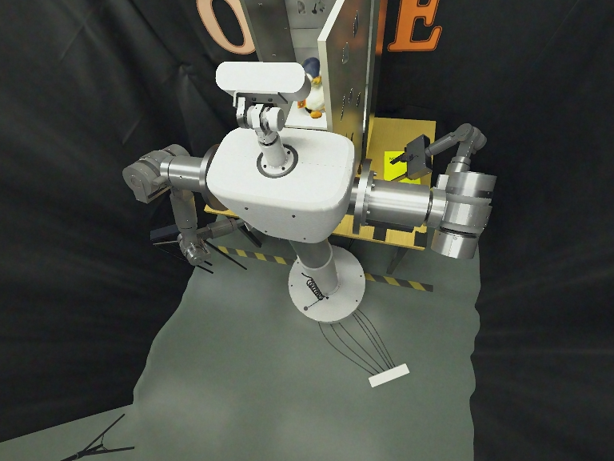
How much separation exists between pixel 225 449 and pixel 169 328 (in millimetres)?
923

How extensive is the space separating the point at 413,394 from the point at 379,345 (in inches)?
13.01

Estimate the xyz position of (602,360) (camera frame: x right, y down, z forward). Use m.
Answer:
(0.921, 0.405, 0.779)

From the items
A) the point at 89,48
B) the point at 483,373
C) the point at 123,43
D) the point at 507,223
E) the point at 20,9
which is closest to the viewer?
the point at 20,9

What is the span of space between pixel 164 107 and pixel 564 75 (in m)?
2.00

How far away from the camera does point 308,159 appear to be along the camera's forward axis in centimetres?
51.9

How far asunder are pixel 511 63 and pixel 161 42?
1766 mm

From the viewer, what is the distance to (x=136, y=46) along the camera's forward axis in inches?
51.03

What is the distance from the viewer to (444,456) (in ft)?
4.70

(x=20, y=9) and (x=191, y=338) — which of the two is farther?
(x=191, y=338)

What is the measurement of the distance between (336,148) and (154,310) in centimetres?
189.0

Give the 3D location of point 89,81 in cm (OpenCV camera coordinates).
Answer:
(-98.9, -67.9, 113.8)

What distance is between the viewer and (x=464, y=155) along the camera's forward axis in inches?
35.03

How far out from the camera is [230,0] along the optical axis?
1136 millimetres

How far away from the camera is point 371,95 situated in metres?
0.90

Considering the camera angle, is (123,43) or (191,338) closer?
(123,43)

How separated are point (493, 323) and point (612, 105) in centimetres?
116.8

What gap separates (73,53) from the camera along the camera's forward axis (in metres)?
1.07

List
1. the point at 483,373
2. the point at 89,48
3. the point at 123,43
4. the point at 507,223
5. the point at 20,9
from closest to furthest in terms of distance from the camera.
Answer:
the point at 20,9 < the point at 89,48 < the point at 123,43 < the point at 483,373 < the point at 507,223

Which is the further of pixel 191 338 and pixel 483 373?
pixel 191 338

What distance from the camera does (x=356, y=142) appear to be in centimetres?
98.7

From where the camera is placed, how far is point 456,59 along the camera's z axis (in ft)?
3.89

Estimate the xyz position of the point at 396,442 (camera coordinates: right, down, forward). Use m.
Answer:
(0.532, 1.261, 1.491)
